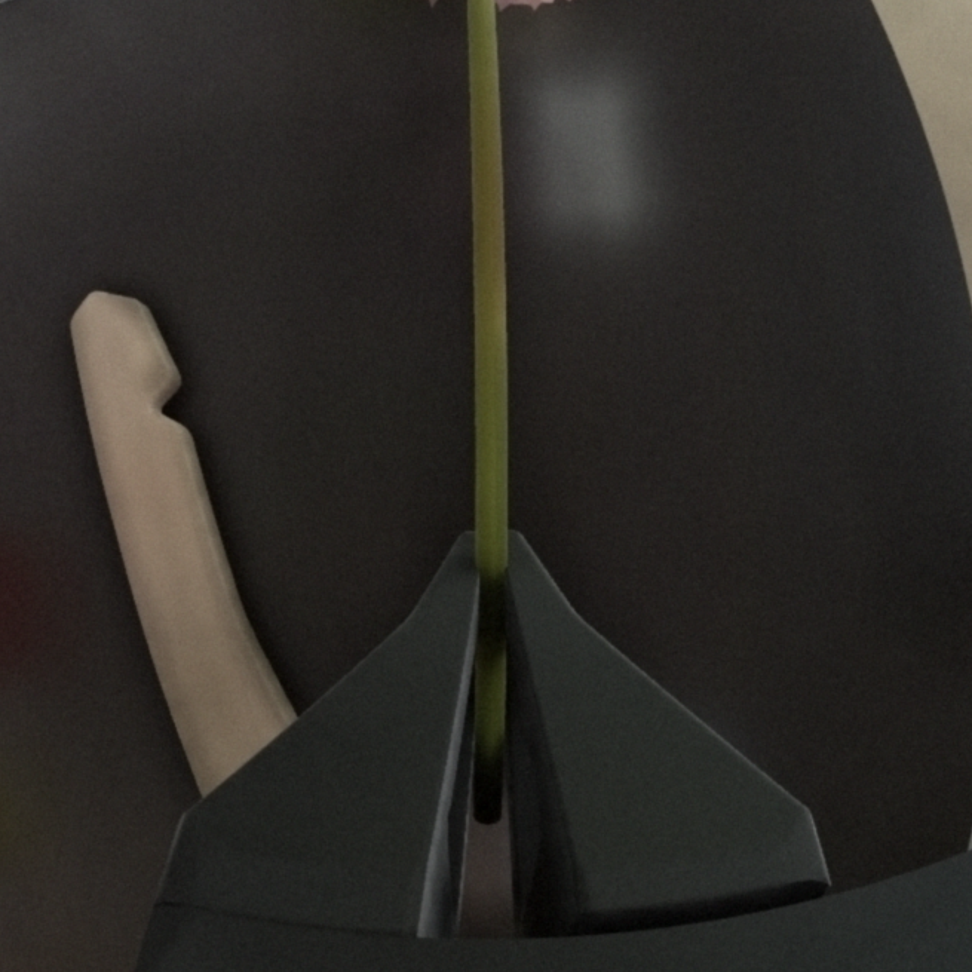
How much should the hand move in the plane normal to the approach direction to point right at the beige wooden hanger at pixel (x=211, y=640)?
=> Left 6.3 centimetres and down 3.9 centimetres
Along the line the hand is pointing, how far ahead of the fingertips does the beige wooden hanger at pixel (x=211, y=640) lie?
=> About 0.8 centimetres
